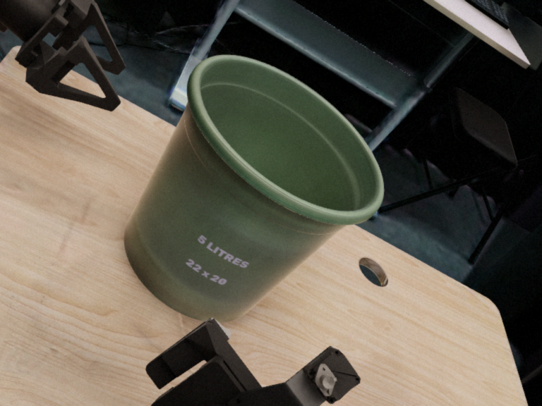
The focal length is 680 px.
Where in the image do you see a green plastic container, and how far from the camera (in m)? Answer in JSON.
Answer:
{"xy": [210, 187], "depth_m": 0.591}

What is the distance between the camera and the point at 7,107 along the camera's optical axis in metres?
0.752

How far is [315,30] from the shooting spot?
2.424 metres

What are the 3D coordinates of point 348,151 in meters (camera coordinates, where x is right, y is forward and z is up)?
(0.082, 0.723, 0.054)

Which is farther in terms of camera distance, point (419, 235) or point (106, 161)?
point (419, 235)

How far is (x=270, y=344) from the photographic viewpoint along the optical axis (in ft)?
2.387

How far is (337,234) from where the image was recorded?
0.957 meters

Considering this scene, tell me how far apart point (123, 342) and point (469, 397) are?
0.470m

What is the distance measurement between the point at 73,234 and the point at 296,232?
232 mm

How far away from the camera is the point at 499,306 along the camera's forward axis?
2.220 meters

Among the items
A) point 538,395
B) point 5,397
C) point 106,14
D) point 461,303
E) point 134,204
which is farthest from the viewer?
point 106,14

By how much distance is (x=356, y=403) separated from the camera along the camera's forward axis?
0.739 m

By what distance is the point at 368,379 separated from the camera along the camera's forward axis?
778mm

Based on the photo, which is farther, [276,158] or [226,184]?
[276,158]

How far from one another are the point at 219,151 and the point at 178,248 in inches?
4.85

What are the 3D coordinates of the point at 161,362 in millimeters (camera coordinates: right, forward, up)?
(-79, 495, -116)

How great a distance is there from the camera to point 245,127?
75.2 cm
